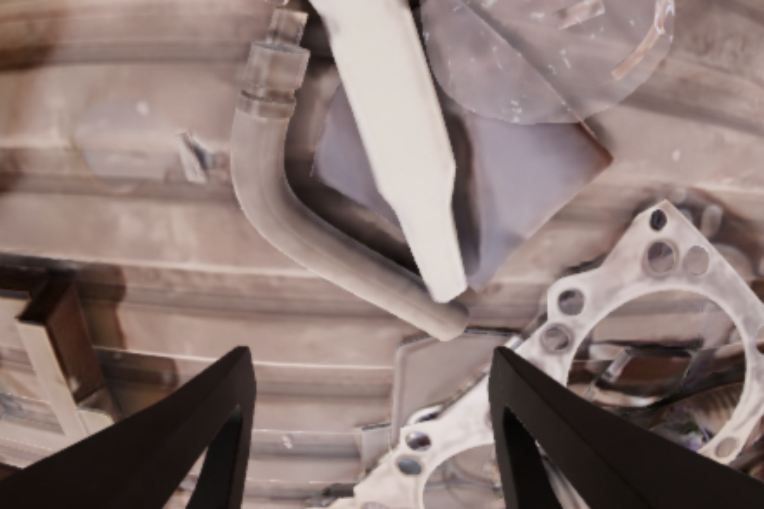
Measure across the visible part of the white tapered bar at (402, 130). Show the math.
Physical size ≈ 4.2 cm
Edges: (364, 146), (441, 115)
Apparent size = sqrt((441 - 364)^2 + (146 - 115)^2) = 83 px
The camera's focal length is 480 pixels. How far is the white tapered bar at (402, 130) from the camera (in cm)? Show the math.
Depth = focal length * physical size / apparent size = 480 * 4.2 / 83 = 24.3 cm
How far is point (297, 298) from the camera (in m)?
0.32
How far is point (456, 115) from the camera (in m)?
0.26
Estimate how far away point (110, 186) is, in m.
0.26
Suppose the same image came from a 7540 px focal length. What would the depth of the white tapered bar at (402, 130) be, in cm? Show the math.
Depth = focal length * physical size / apparent size = 7540 * 4.2 / 83 = 381.5 cm
